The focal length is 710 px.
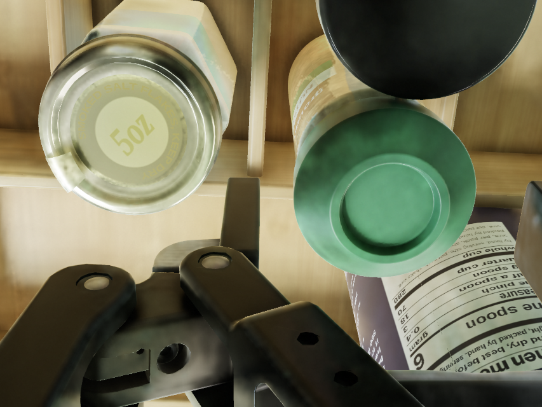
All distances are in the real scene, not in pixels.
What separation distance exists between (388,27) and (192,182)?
0.237 feet

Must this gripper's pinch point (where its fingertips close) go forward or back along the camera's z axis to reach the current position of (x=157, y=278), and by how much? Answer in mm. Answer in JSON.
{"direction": "back", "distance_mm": 47}

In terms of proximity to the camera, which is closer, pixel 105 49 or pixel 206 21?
pixel 105 49

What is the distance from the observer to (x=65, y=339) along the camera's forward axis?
9.7 centimetres

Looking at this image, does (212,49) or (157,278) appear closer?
(157,278)

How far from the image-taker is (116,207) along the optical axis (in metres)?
0.203

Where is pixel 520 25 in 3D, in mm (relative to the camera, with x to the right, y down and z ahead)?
(56, -40, 158)

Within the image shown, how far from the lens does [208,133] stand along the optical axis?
194 mm

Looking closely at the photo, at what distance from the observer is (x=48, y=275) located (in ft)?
0.992

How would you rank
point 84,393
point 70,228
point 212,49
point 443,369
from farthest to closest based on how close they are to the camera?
point 70,228 → point 212,49 → point 443,369 → point 84,393

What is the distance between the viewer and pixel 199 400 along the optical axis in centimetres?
12.0

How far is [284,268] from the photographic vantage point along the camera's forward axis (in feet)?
0.990

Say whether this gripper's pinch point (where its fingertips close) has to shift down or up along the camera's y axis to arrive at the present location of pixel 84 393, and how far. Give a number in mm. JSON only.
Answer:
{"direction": "down", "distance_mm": 29}

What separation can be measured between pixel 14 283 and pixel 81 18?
12.3cm

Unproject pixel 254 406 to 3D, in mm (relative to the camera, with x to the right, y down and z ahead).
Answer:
(-2, 28, 97)

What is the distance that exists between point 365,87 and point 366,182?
0.112 feet

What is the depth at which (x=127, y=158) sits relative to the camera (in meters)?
0.199

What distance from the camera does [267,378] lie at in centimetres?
9.1

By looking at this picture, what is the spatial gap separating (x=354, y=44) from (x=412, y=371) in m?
0.086

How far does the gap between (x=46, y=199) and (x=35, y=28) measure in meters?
0.068

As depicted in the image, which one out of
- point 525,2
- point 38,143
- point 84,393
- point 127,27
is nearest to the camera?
point 84,393

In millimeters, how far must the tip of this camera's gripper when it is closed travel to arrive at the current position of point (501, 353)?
46

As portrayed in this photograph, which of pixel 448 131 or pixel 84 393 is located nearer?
pixel 84 393

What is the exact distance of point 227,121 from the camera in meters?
0.211

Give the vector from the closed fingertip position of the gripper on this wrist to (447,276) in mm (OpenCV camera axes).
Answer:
(25, 21, 42)

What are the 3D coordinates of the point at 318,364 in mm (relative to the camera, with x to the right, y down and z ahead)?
(6, 20, 86)

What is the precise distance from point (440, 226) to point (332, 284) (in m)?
0.146
